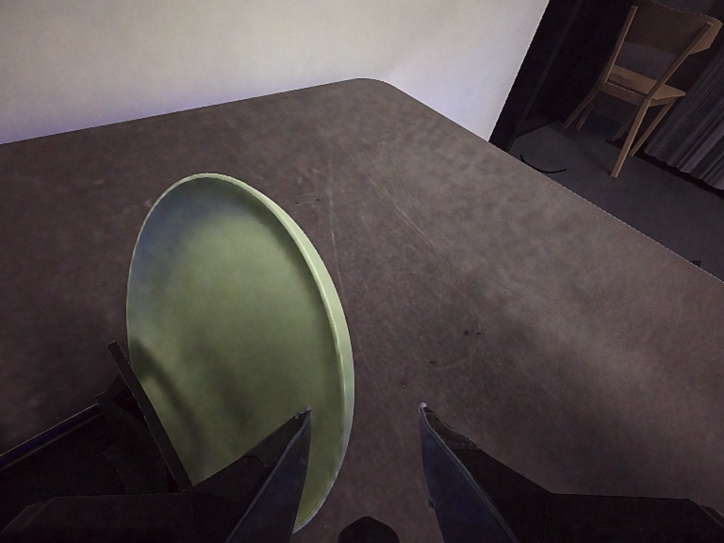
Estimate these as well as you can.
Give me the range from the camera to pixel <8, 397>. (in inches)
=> 10.0 in
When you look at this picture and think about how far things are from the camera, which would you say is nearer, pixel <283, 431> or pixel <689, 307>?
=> pixel <283, 431>
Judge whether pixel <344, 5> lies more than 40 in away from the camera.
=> no
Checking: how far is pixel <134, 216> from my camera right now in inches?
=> 15.2 in
